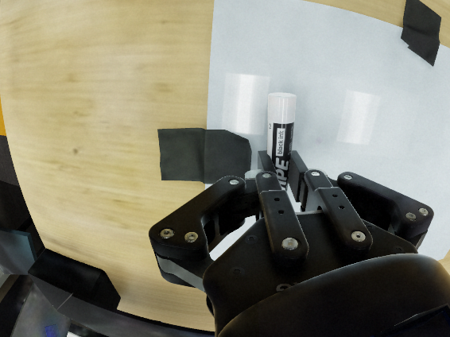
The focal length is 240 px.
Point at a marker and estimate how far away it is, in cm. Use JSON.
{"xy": [284, 123], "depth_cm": 14.6}
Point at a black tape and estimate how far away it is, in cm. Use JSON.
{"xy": [217, 149], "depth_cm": 18.7}
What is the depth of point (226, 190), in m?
0.11
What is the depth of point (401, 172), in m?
0.20
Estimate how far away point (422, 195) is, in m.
0.21
